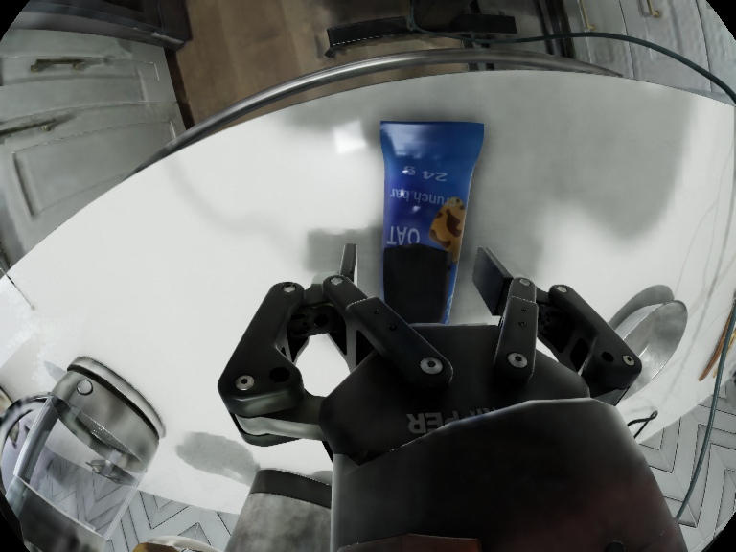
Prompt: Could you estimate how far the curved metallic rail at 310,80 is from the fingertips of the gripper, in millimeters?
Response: 165

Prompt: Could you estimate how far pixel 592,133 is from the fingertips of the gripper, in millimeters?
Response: 140

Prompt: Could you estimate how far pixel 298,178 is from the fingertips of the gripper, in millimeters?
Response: 78

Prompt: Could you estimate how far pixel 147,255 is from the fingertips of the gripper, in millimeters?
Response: 185

